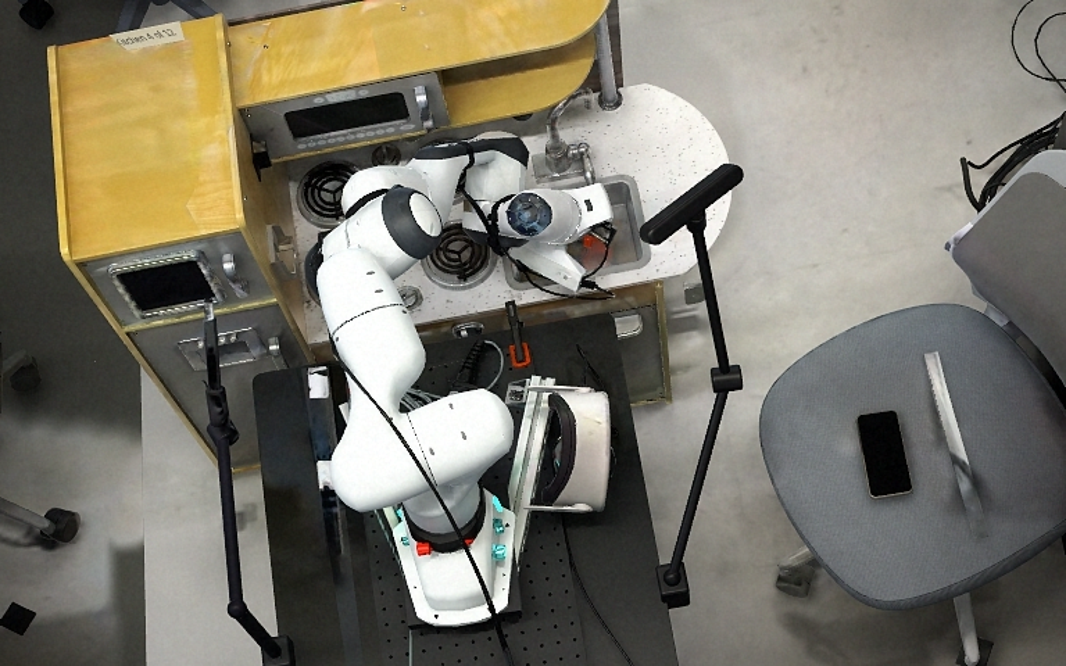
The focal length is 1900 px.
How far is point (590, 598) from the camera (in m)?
2.88
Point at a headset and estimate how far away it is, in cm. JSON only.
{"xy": [582, 458], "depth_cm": 281.3}
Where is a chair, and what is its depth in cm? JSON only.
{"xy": [984, 396], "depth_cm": 320.3}
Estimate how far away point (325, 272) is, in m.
2.61
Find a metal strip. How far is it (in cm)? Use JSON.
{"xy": [970, 493], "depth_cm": 313.1}
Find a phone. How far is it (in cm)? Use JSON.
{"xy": [877, 441], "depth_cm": 317.4}
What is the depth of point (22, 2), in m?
4.21
